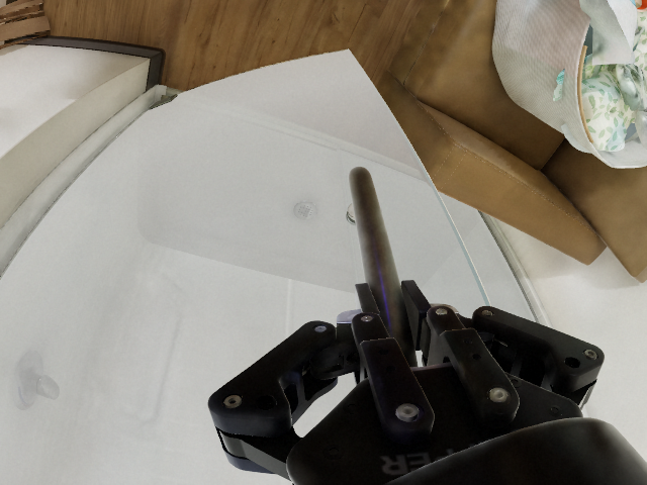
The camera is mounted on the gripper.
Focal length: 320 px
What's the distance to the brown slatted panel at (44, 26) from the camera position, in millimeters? around 731 millimeters
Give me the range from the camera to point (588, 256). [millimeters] around 720 millimeters
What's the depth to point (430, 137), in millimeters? around 588 millimeters
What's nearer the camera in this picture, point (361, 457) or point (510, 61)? point (361, 457)
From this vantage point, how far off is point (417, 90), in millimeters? around 696 millimeters
